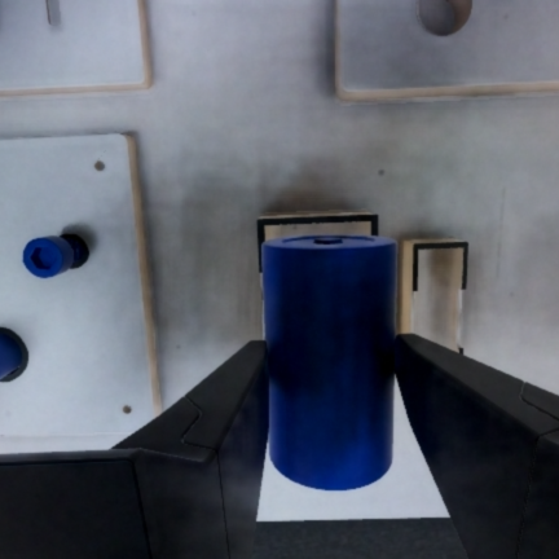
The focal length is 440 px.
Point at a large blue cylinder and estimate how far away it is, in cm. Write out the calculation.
Position in the image: (309, 340)
Endpoints: (329, 234), (329, 490)
Size in the image = 490 − 234 = 256 px
Actual size ≈ 6.0 cm
Depth = focal length × actual size / size in the image = 440 × 6.0 / 256 = 10.3 cm
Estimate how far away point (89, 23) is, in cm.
14.1
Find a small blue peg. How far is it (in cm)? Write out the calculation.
Position in the image: (40, 252)
Endpoints: (23, 256), (81, 256)
Size in the image = 81 − 23 = 58 px
Actual size ≈ 2.0 cm
Depth = focal length × actual size / size in the image = 440 × 2.0 / 58 = 15.2 cm
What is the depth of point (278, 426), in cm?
10.7
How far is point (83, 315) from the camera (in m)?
0.16
